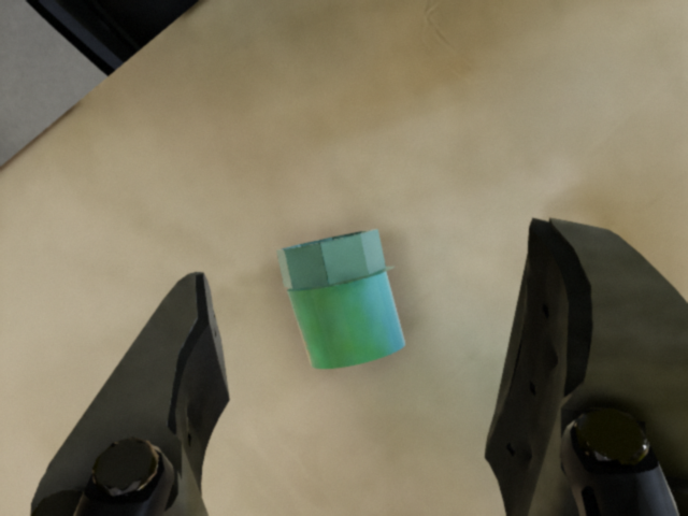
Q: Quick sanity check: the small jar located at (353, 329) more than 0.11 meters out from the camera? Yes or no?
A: Yes.
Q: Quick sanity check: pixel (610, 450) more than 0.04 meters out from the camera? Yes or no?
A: Yes.
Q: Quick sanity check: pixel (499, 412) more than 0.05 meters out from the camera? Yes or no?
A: Yes.
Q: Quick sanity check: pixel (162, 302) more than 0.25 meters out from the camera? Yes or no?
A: No.
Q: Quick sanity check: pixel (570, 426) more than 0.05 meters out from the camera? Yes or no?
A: Yes.
